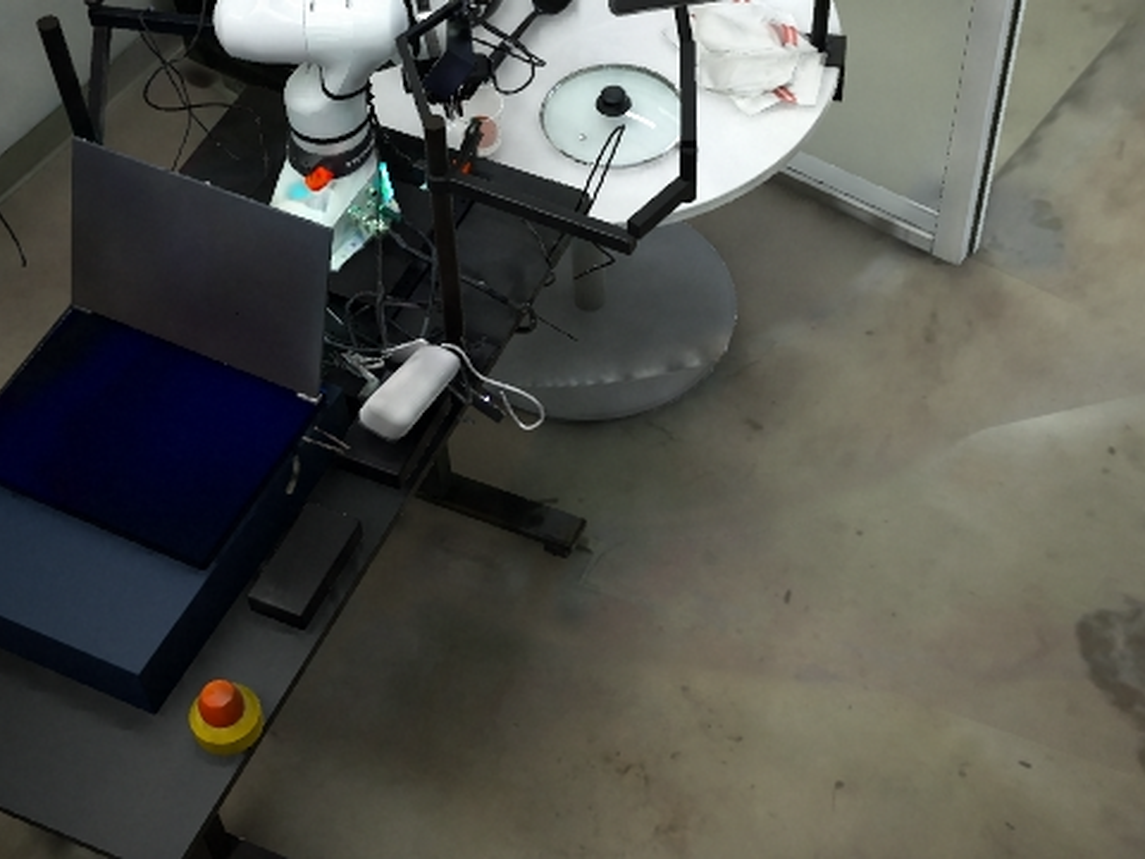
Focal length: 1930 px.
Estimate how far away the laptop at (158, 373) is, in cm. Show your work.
Physical size ≈ 44.6 cm
Edge pixels: (100, 526), (229, 191)
Size in the image = √((229 − 100)² + (526 − 191)²) = 359 px
Depth = focal length × physical size / size in the image = 1930 × 44.6 / 359 = 239.8 cm
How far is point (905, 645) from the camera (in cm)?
347.2
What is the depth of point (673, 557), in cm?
358.0
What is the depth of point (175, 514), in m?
2.39
